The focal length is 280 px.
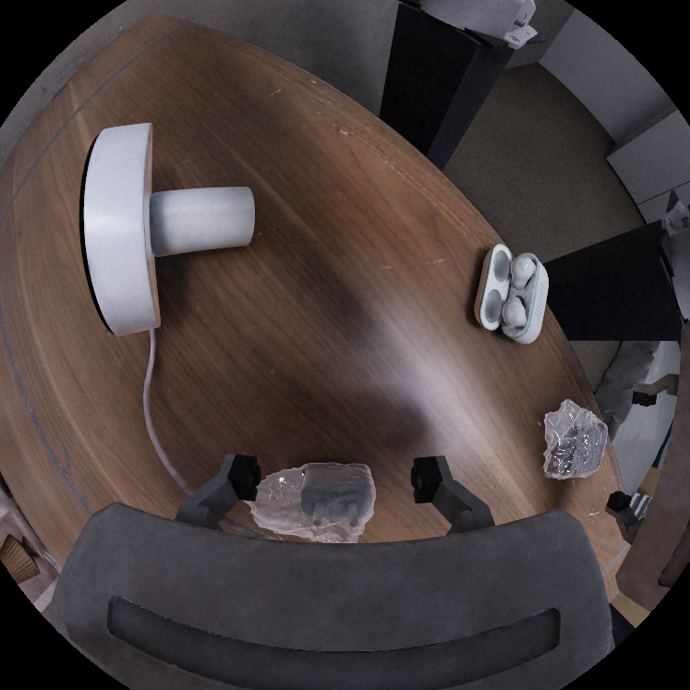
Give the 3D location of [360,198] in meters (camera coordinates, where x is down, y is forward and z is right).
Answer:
(-0.101, 0.175, 0.011)

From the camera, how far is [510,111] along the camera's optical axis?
1.036m

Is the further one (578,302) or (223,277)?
(578,302)

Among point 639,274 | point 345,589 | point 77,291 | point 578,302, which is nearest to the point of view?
point 345,589

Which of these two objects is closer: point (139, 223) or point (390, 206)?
point (139, 223)

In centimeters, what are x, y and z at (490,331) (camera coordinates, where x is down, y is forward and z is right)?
(-1.0, 17.8, 10.1)

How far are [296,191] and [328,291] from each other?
0.077 metres

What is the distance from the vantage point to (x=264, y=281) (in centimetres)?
17.6

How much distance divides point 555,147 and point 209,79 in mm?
1888

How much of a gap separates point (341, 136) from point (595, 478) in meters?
0.395

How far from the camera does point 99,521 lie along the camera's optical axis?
64 millimetres

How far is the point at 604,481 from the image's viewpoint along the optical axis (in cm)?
18.2

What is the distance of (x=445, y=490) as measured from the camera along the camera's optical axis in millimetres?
104

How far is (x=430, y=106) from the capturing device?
340 millimetres

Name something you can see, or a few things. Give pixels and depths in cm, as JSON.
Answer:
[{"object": "adapter", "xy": [305, 502], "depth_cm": 13.2}, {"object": "white switch cord", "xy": [186, 488], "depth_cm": 12.1}, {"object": "white round lamp", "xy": [129, 232], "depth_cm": 7.9}, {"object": "earbud", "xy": [520, 272], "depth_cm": 15.1}]

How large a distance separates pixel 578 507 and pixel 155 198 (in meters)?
0.426

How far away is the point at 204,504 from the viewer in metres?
0.095

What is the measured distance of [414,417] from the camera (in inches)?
7.01
